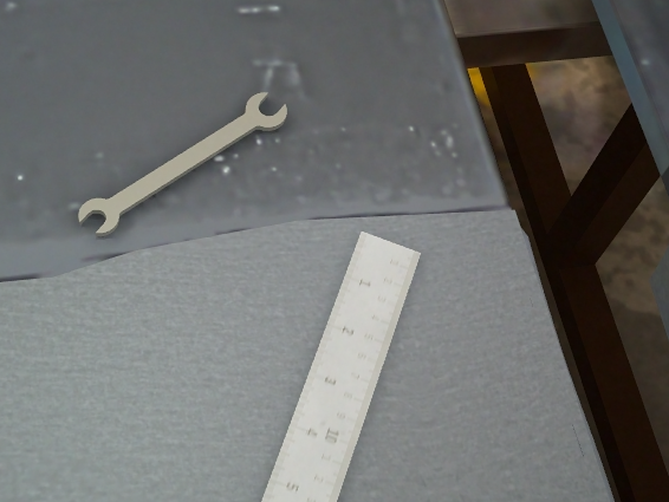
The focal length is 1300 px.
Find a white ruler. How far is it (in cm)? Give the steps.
Pixel: (364, 300)
Edge pixels: (311, 366), (374, 389)
Size in the image = √((374 - 311)² + (389 - 366)²) = 67 px
Physical size ≈ 3.0 cm
Distance from the camera = focal length · physical size / size in the image = 1300 · 3.0 / 67 = 58.2 cm
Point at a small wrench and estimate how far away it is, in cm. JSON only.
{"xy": [214, 147], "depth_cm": 61.4}
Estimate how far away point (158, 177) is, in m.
0.60
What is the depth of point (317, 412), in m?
0.56
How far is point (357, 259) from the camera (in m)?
0.60
